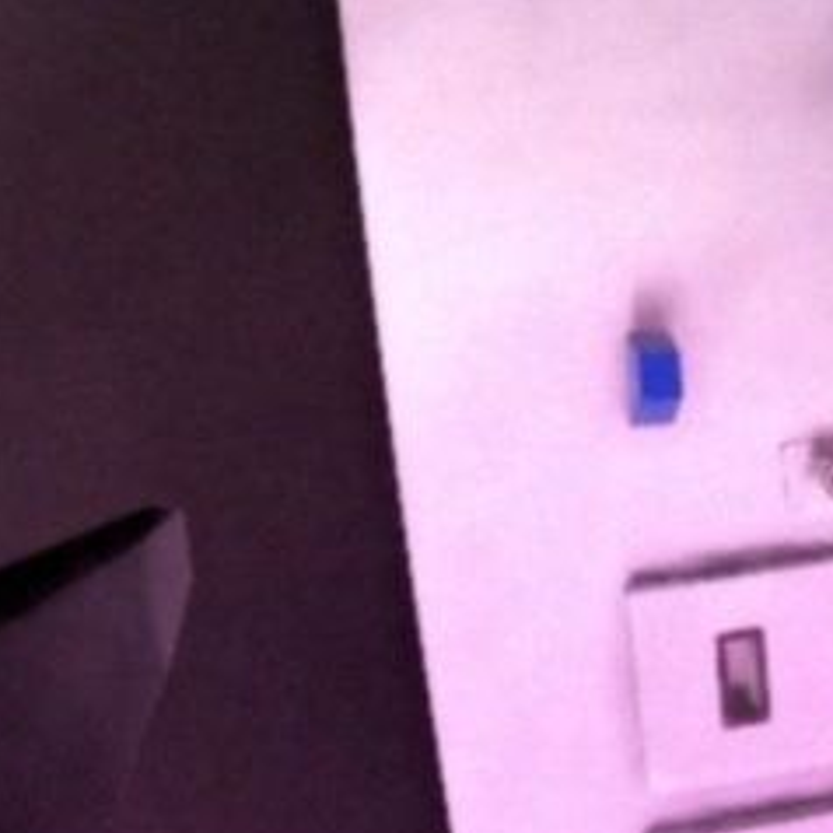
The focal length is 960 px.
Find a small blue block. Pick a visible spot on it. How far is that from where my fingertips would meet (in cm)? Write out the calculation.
Where the fingertips would meet: at (549, 557), depth ≈ 11.2 cm
Small blue block: at (645, 379), depth ≈ 19.8 cm
Forward = object depth - fingertip depth = 19.8 - 11.2 = 8.6 cm
Right of the fingertips ≈ 2.7 cm
Down from the fingertips ≈ -2.6 cm
Straight-line distance = √(forward² + right² + down²) = √(8.6² + 2.7² + (-2.6)²) = 9.4 cm
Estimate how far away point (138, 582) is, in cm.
9.5
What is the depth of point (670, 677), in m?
0.218
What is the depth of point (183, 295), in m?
0.233
